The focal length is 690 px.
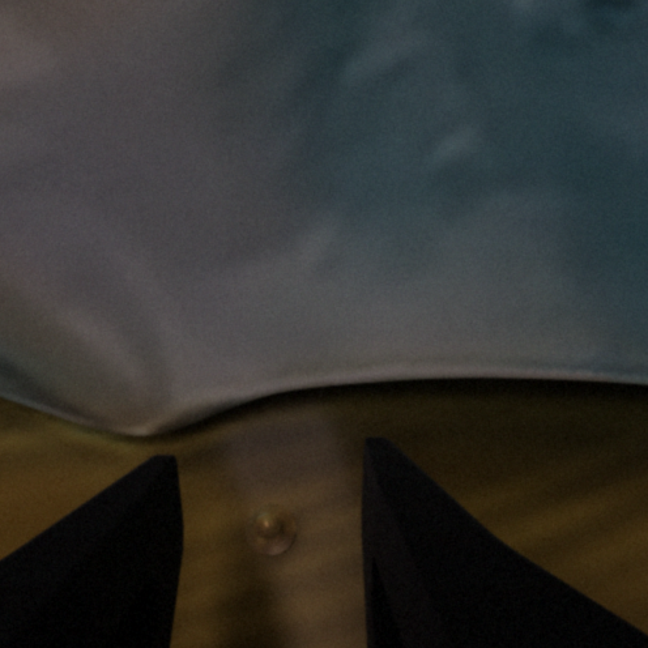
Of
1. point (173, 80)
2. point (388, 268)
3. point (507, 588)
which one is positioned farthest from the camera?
point (173, 80)

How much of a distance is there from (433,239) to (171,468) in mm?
58

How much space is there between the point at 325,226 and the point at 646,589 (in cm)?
7.6

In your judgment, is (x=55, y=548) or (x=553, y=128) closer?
(x=55, y=548)

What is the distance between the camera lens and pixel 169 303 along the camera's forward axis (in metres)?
0.126

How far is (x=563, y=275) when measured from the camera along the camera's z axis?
114 mm

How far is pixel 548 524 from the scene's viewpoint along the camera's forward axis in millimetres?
111

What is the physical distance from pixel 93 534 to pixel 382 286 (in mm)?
68

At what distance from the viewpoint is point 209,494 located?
120 mm

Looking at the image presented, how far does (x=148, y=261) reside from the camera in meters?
0.128

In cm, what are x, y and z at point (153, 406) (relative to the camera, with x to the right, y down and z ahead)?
(-3.0, 1.5, 12.3)

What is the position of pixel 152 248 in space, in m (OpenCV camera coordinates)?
(-0.032, -0.014, 0.128)

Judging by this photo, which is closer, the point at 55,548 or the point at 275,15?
the point at 55,548

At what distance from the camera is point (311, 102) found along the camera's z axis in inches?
5.09

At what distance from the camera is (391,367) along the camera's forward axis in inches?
4.49

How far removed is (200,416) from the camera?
0.396 ft

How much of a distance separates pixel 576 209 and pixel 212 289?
0.064 metres

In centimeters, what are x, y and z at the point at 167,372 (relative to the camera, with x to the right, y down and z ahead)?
(-2.8, 0.9, 12.4)

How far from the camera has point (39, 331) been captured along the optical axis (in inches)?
5.06

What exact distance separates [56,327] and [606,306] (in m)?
0.097

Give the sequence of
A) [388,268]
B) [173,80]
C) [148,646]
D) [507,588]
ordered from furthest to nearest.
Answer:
[173,80], [388,268], [148,646], [507,588]

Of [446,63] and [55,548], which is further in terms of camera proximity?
[446,63]

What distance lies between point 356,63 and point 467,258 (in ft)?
0.145
